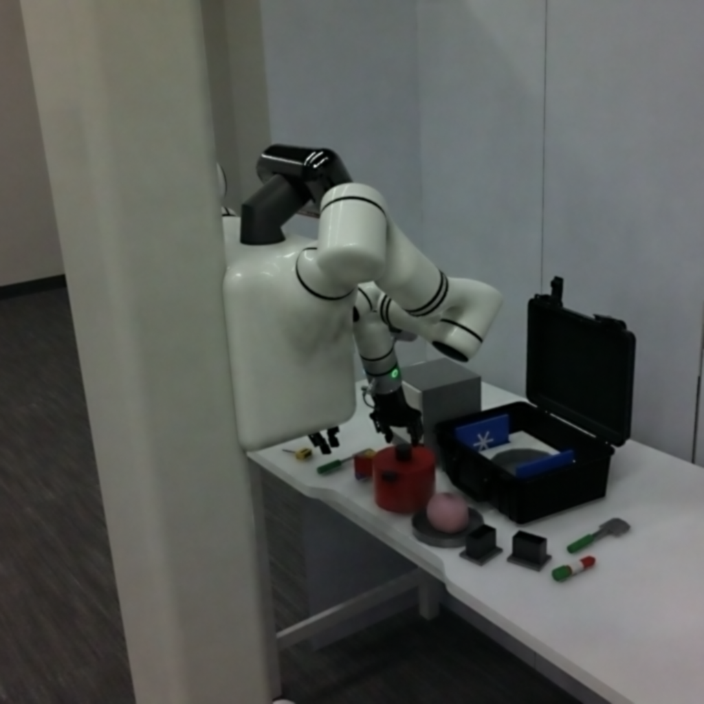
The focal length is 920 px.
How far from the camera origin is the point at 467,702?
224.2 centimetres

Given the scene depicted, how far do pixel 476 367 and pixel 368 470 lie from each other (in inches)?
25.17

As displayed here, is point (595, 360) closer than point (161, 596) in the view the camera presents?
No

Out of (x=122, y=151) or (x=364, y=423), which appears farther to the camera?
(x=364, y=423)

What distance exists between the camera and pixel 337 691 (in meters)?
2.31

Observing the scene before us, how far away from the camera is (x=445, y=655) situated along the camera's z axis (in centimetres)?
241.4

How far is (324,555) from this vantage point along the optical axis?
2.40 meters

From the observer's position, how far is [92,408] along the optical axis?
1.31 meters

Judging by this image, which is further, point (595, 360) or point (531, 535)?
point (595, 360)

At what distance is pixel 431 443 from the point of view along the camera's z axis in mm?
1805

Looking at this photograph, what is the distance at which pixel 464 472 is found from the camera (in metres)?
1.70

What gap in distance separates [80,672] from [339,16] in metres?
1.78

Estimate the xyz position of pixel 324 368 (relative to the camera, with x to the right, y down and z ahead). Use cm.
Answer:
(-3.8, 2.2, 127.4)

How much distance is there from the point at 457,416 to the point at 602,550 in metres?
0.42

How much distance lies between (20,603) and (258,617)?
167.8 centimetres

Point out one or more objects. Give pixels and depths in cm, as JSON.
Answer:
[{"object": "black box", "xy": [579, 392], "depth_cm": 173.9}, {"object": "green-capped test tube", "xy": [582, 563], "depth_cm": 144.5}, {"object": "red pot lid", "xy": [409, 464], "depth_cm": 165.3}, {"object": "holder", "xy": [482, 544], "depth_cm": 148.4}]

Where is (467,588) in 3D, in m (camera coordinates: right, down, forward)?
(0.178, 0.366, 1.424)

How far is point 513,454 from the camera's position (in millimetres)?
1775
